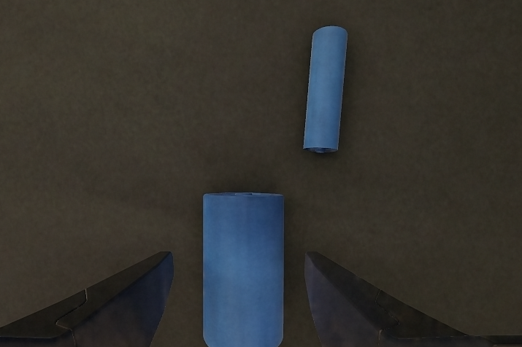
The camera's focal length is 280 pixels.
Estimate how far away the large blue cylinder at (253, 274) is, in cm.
10.7
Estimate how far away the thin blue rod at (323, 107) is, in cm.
11.3
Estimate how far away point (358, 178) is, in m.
0.13
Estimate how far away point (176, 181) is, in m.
0.13
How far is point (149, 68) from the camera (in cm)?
12.9
